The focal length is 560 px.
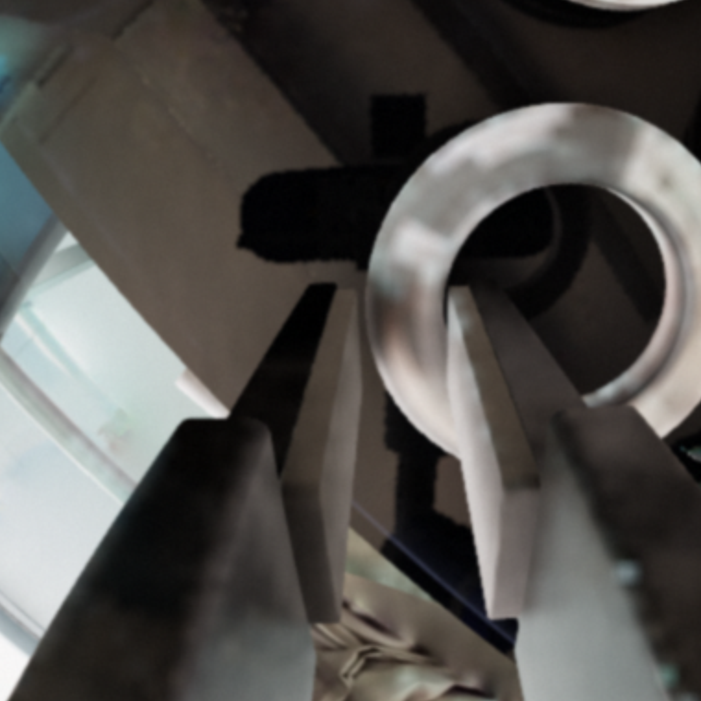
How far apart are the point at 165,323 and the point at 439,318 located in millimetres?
79

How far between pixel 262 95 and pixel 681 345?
10.0 cm

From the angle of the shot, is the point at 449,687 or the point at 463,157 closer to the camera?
the point at 463,157

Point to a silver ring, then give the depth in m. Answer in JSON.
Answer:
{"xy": [659, 377], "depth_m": 0.087}

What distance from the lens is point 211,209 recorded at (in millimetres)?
127

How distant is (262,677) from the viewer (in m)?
0.03

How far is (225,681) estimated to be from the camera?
0.03 meters

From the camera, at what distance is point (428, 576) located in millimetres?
163

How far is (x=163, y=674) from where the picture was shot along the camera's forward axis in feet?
0.07

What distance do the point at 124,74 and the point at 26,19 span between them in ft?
0.12

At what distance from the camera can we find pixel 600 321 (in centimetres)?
12.9

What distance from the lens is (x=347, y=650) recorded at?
1.521 feet

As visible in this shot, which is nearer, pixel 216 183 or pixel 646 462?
pixel 646 462

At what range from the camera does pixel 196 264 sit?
132 mm

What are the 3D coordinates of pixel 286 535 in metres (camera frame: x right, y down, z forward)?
(-0.005, 0.015, 0.043)

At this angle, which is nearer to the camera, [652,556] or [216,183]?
[652,556]

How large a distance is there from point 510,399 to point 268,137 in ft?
0.30

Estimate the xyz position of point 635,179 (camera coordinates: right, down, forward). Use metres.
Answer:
(0.043, -0.026, 0.075)
